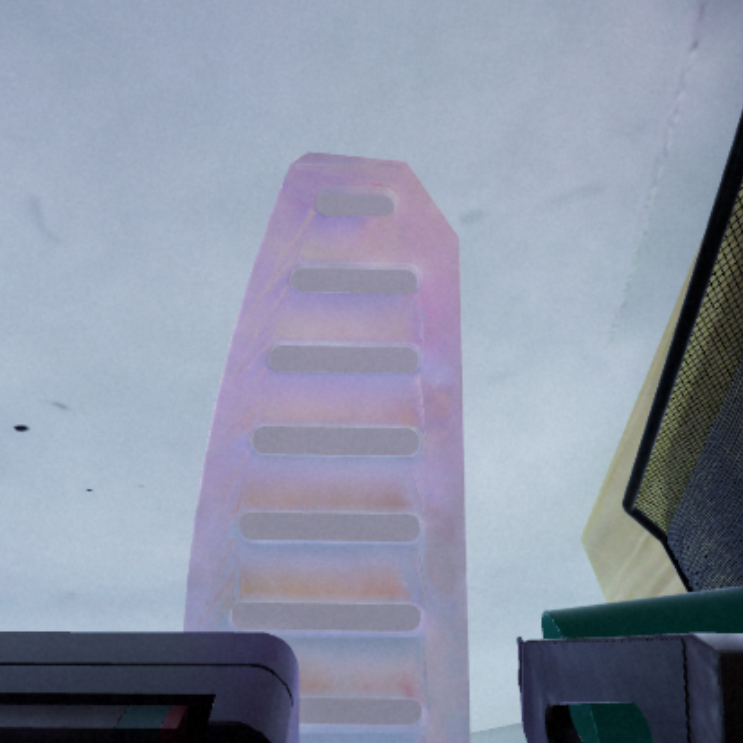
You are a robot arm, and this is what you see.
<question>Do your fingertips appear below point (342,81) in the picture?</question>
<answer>yes</answer>
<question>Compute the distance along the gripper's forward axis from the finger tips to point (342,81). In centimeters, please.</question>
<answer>8.5</answer>
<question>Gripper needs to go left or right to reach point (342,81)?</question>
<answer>right</answer>
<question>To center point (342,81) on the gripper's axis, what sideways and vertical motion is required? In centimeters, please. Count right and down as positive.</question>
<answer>(1.1, -17.1)</answer>
